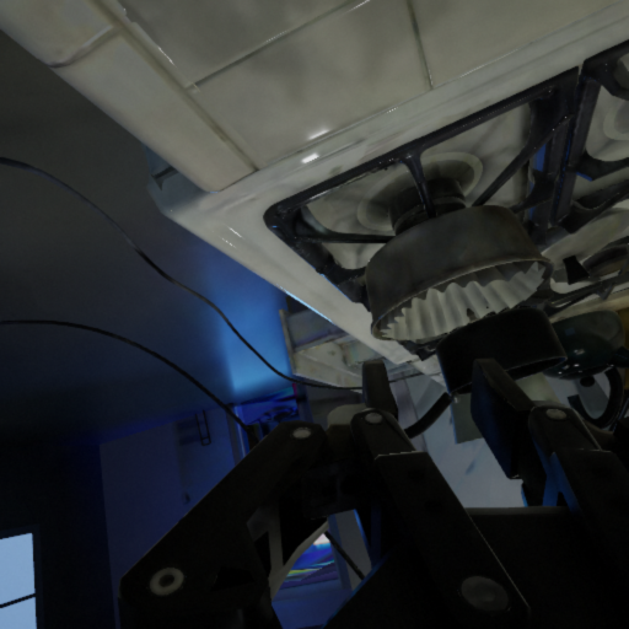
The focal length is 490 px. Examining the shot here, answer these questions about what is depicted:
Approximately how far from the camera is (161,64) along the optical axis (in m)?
0.225

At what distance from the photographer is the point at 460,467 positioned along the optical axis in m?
1.621

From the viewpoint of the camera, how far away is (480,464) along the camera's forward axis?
160.0cm

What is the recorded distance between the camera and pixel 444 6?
9.12 inches

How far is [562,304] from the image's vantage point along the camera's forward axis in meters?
0.888

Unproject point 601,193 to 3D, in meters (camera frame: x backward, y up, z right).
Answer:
(-0.511, 0.125, 0.297)

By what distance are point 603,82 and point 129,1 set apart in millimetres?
277

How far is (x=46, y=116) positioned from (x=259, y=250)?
127.8 cm

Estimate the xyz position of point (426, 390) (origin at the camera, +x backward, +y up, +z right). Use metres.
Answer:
(-1.714, -0.262, 0.390)

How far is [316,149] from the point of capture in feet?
1.016

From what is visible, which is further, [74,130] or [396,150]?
[74,130]

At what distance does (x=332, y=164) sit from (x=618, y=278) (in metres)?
0.731

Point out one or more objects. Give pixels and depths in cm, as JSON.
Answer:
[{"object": "burner grate", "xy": [554, 90], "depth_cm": 31.4}]

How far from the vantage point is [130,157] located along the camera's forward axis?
1.603m

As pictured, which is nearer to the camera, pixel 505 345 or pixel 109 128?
pixel 505 345

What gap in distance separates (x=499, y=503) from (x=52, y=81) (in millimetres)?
1757

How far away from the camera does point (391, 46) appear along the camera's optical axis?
246 mm

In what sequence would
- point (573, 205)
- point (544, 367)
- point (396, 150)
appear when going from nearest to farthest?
point (396, 150) → point (573, 205) → point (544, 367)
